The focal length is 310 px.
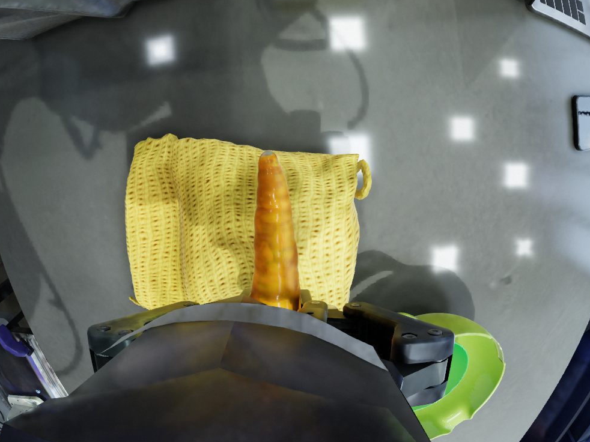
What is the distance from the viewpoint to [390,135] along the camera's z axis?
10.25 inches

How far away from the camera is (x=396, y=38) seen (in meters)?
0.232

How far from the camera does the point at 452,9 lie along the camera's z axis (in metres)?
0.223

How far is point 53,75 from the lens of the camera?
21.4 centimetres

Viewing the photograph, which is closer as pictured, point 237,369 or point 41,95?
point 237,369

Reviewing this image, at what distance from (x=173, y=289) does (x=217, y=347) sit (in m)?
0.262

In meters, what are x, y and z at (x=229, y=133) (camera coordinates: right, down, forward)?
(-0.055, -0.075, 0.250)

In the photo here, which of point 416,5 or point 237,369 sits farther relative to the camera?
point 416,5

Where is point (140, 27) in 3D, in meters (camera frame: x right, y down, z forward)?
(-0.137, -0.173, 0.212)

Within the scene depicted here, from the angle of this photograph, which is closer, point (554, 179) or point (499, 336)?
point (554, 179)

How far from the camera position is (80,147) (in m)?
0.240

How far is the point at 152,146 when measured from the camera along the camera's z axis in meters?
0.228

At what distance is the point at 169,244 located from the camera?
25.4cm

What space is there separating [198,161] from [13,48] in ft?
0.905

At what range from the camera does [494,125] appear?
0.262 metres

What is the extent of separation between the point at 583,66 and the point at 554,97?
9.2cm

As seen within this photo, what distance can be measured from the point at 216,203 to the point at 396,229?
0.571ft

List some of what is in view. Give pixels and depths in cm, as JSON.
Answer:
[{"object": "carrot", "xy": [282, 284], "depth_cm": 16.3}]
